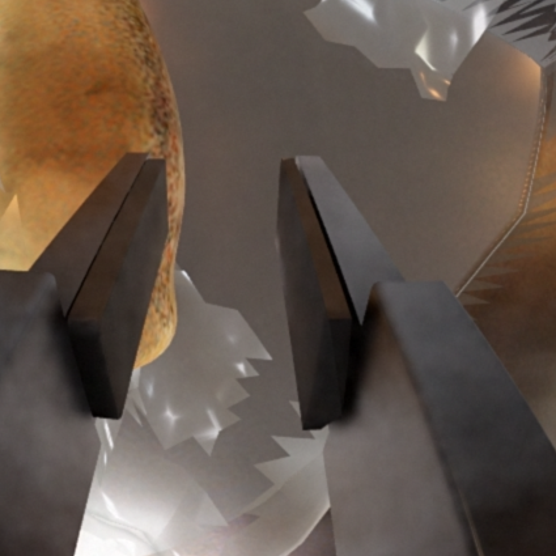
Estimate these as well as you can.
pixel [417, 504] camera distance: 0.9 inches
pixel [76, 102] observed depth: 3.0 inches
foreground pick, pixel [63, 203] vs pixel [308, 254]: Pixel [308, 254]
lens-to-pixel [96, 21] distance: 3.1 inches
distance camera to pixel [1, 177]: 2.9 inches
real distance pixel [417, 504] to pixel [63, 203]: 3.1 inches
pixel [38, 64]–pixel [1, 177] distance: 1.0 inches
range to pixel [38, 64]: 2.9 inches
